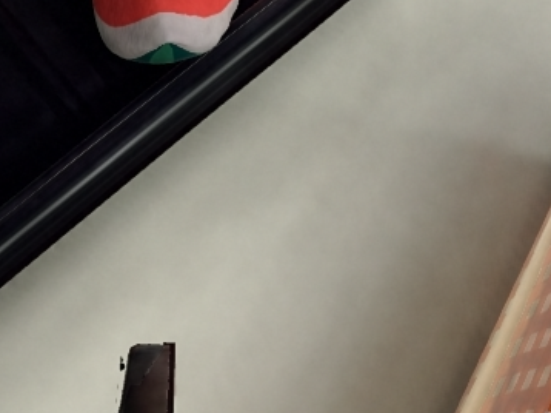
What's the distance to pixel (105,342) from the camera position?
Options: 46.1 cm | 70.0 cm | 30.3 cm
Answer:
30.3 cm
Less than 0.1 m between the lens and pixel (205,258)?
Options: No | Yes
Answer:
No
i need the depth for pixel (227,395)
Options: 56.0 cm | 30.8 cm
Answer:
30.8 cm
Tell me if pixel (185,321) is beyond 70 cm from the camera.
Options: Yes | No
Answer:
No
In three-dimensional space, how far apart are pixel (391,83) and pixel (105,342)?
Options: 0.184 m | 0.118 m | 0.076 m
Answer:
0.118 m
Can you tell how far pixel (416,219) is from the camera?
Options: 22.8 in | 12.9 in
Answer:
12.9 in
